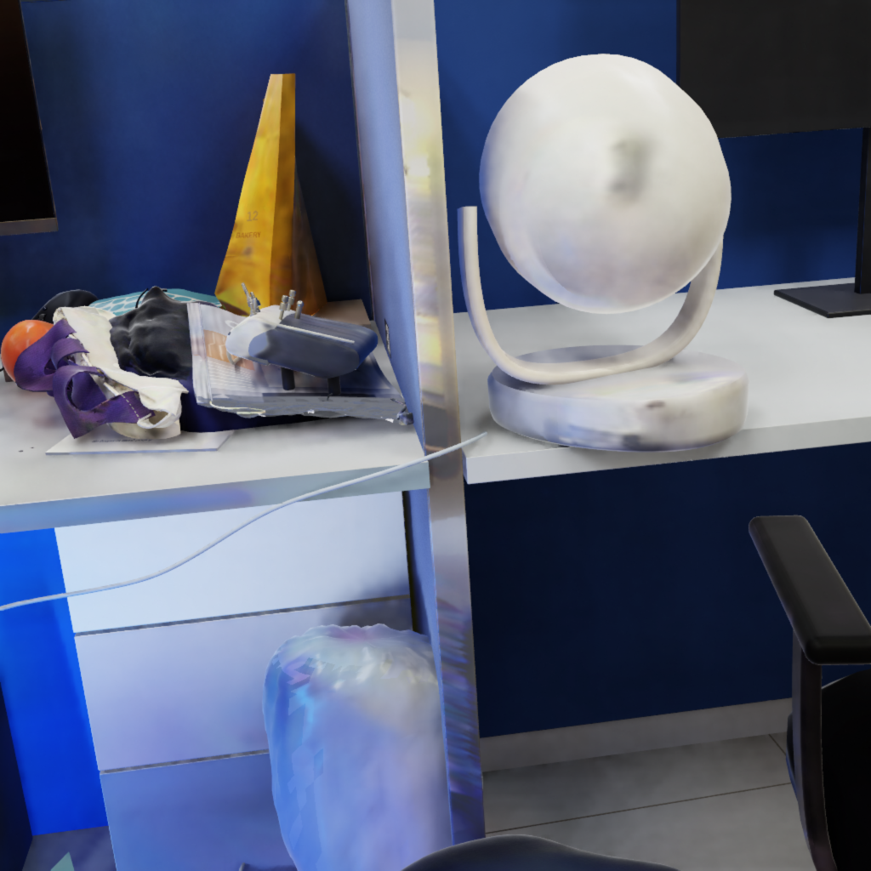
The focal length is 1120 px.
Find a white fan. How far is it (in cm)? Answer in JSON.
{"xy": [596, 132], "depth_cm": 86.1}
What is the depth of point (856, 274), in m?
1.45
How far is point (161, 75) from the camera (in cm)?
140.0
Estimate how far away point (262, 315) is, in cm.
107.2
